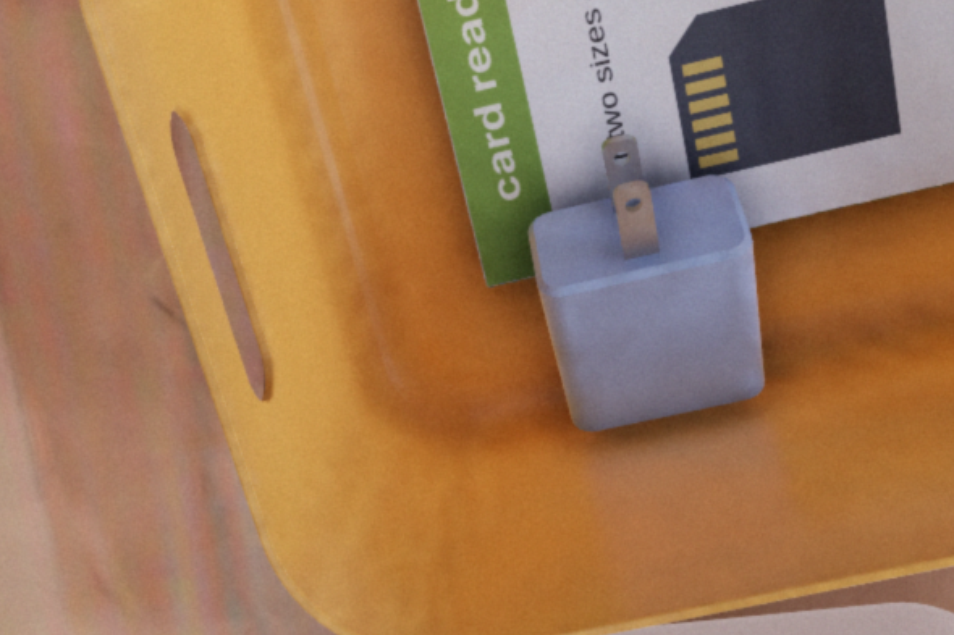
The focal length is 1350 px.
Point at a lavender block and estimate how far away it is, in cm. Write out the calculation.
Position in the image: (673, 291)
Opposite edges: (540, 297), (753, 253)
Apparent span = √((753 − 540)² + (297 − 253)²) = 217 px
True span ≈ 3.8 cm
Depth = focal length × true span / apparent span = 1350 × 3.8 / 217 = 23.6 cm
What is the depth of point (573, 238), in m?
0.244
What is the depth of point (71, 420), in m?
0.294
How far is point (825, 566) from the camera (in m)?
0.211
